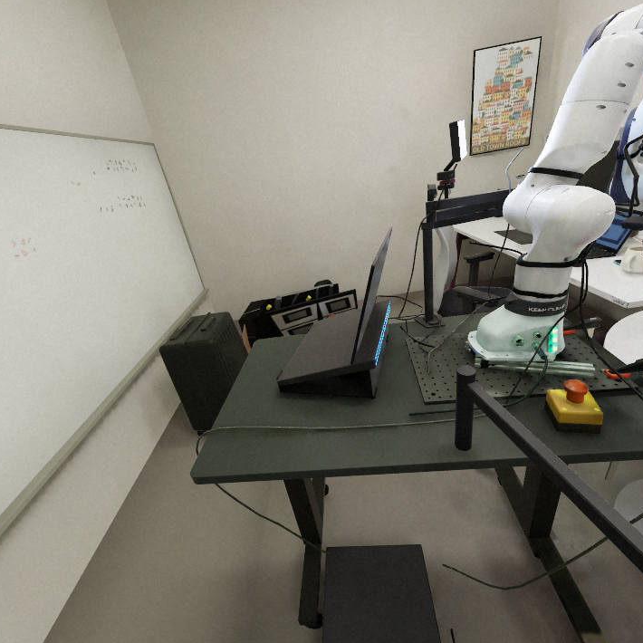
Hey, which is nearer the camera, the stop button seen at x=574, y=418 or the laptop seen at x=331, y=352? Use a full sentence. Comparing the stop button seen at x=574, y=418 and the laptop seen at x=331, y=352, the smaller distance from the camera belongs to the stop button.
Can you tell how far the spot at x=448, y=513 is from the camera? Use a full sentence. The range from the camera to the spot at x=448, y=513 is 1.36m.
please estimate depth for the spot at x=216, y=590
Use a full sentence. Relative to the camera, the spot at x=216, y=590 sits at a depth of 1.24m.
